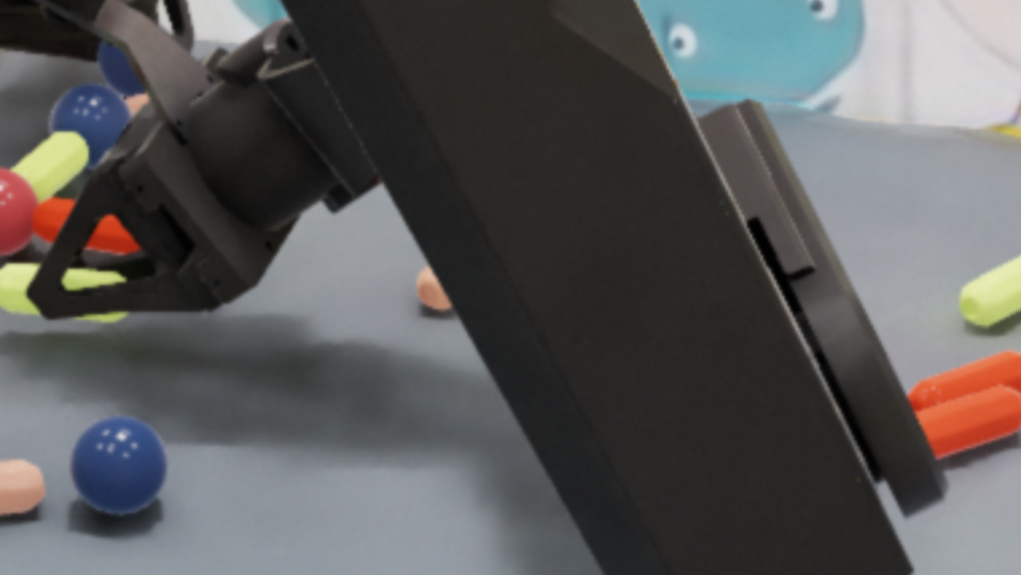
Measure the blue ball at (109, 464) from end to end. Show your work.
Actual size ≈ 3.5 cm
Edges: (69, 464), (169, 464)
Size in the image = 169 - 69 = 100 px
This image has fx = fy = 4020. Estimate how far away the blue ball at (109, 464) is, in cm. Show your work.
Depth = focal length × actual size / size in the image = 4020 × 3.5 / 100 = 140.7 cm
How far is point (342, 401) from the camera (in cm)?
151.5
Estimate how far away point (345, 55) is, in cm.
108.0
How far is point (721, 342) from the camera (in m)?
1.144
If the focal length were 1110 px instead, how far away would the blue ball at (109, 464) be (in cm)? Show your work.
Depth = focal length × actual size / size in the image = 1110 × 3.5 / 100 = 38.9 cm
